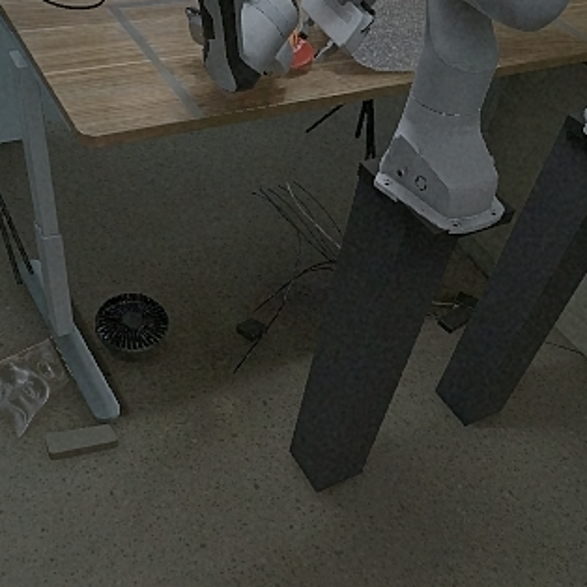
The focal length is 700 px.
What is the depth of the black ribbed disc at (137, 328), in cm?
197.4
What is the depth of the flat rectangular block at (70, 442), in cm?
170.0
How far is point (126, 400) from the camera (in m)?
1.89
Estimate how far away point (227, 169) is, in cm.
266.4
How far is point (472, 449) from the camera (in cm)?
191.7
